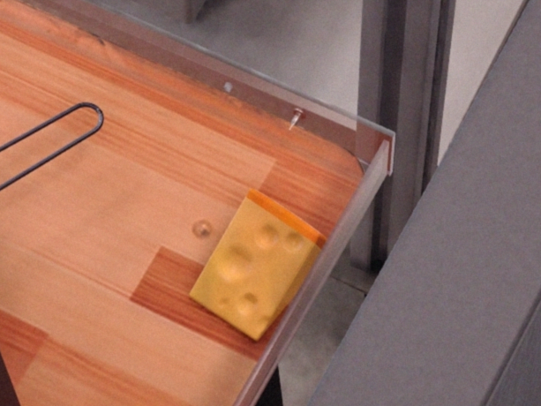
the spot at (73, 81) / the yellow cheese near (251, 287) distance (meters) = 0.138
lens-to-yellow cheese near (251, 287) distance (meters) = 1.153
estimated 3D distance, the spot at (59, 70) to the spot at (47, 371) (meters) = 0.150
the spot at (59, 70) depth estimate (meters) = 1.215
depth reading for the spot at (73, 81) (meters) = 1.212
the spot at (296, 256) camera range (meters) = 1.145
